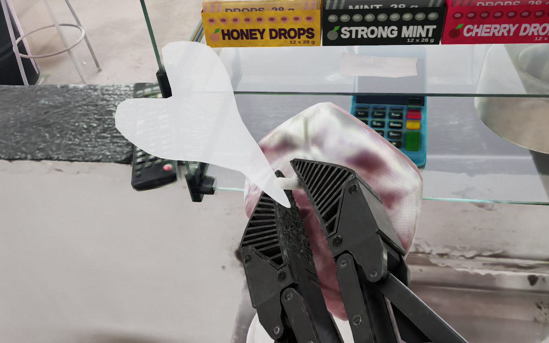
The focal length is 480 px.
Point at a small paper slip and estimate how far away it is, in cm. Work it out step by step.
Position in the image: (368, 65)
Edge pixels: (340, 63), (415, 66)
Span in the image = sqrt((415 - 340)^2 + (66 - 63)^2) = 75 px
Actual span ≈ 6.0 cm
Depth = focal length * actual span / span in the image = 480 * 6.0 / 75 = 38.4 cm
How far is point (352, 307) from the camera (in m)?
0.19
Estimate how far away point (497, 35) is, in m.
0.40
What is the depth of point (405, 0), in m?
0.39
